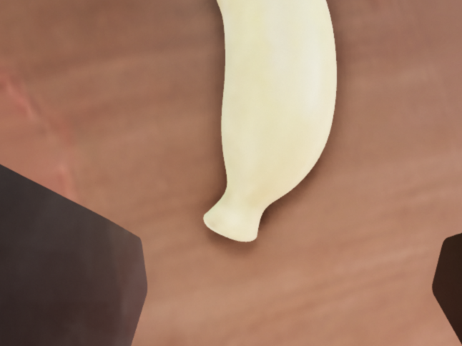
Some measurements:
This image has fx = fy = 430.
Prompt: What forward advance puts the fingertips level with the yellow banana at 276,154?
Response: 43 mm

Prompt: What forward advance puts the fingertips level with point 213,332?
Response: 37 mm

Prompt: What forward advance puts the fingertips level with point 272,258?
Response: 48 mm

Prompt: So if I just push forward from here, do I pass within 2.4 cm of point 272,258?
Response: nope

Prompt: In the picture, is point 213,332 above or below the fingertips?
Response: below

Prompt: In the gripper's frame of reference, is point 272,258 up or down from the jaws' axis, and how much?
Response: down 35 mm

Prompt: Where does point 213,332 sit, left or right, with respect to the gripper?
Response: left

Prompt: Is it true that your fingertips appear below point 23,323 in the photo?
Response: nope

